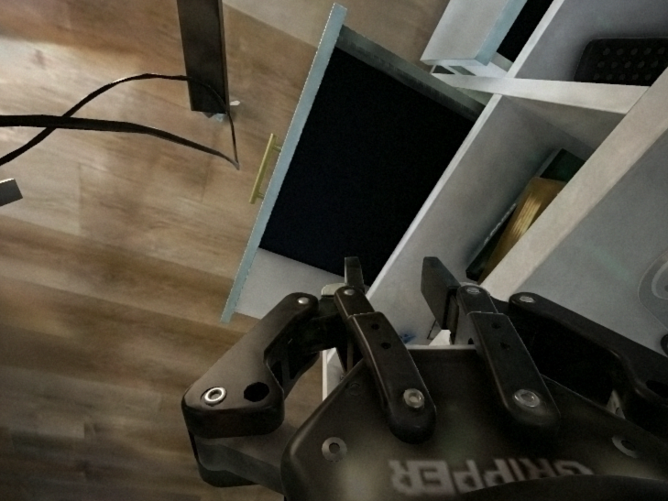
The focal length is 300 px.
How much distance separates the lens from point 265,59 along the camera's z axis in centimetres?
66.9

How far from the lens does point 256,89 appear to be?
69.9cm

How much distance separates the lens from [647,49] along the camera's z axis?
31.5 centimetres

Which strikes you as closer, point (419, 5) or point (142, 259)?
point (419, 5)

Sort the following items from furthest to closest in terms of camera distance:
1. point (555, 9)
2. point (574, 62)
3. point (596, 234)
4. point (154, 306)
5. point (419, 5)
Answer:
point (154, 306) → point (419, 5) → point (574, 62) → point (555, 9) → point (596, 234)

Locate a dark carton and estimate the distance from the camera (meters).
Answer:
[479,260], 0.436 meters

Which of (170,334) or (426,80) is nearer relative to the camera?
(426,80)

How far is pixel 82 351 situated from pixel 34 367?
9.05 inches

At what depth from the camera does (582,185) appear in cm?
22.0

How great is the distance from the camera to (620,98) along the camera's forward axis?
215 millimetres

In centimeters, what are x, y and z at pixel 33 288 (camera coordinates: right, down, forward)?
(-95.9, 12.1, 97.5)

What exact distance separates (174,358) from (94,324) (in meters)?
0.29

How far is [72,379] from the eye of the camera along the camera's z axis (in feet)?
3.97

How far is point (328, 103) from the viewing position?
594 millimetres

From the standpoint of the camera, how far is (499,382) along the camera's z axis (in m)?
0.07

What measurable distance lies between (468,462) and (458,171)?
1.295ft

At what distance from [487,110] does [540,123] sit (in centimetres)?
6.7

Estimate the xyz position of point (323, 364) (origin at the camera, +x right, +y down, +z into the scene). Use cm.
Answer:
(-1.9, 22.6, 60.5)
